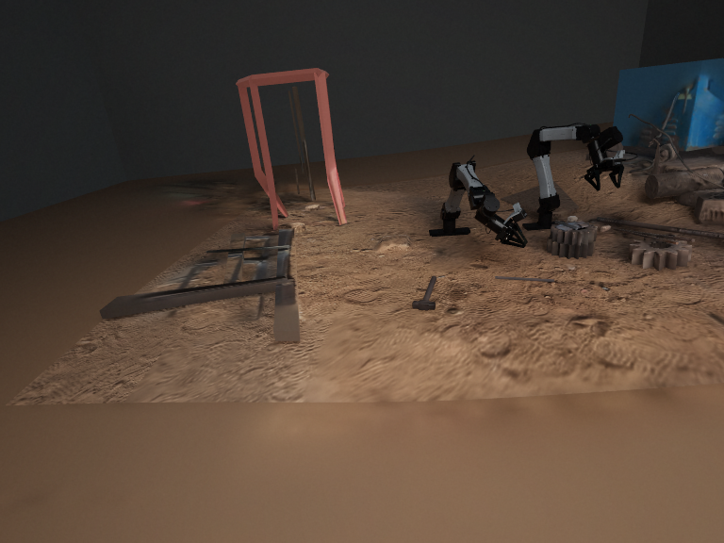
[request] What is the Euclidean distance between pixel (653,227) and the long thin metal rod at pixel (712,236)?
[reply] I'd say 0.23 m.
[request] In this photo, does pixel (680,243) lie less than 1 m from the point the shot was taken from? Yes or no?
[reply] no
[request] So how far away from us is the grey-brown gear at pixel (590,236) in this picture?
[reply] Around 1.68 m.
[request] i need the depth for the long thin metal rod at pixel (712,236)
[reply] Approximately 1.56 m.
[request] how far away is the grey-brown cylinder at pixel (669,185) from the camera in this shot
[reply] 1.95 m.
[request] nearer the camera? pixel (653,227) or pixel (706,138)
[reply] Pixel (653,227), it seems.
